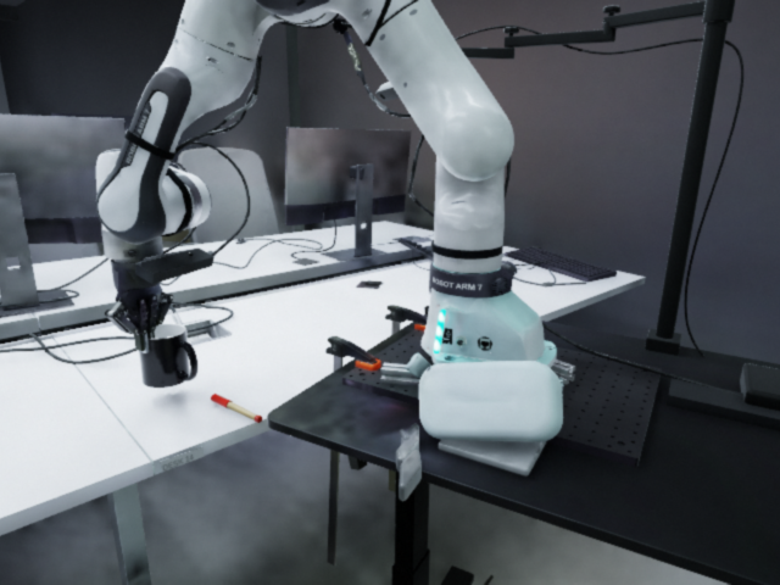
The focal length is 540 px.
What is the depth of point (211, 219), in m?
2.676
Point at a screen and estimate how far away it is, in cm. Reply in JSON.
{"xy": [378, 171], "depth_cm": 218.0}
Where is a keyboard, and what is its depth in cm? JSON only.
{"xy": [552, 260], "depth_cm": 218.4}
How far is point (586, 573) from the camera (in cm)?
161.9
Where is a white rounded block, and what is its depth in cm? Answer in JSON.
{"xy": [514, 413], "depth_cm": 66.2}
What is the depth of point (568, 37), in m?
1.106
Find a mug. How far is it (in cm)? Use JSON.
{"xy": [167, 346], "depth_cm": 98.8}
